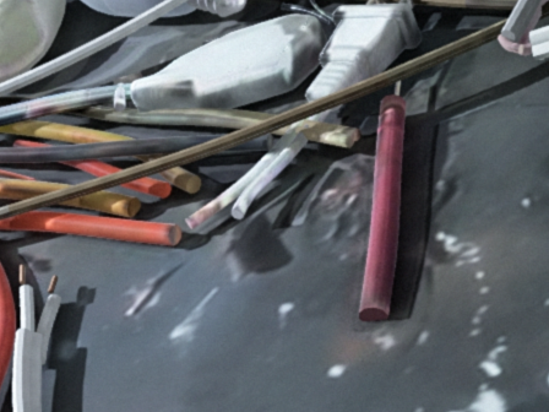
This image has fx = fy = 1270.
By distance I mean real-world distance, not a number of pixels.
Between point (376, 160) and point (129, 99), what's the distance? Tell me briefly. The distance is about 11.3 cm.
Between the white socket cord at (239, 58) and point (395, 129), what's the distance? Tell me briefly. The distance is about 7.4 cm.
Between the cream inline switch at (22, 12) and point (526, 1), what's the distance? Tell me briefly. The distance is about 21.3 cm.
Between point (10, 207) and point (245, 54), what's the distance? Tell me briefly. The distance is about 9.6 cm.
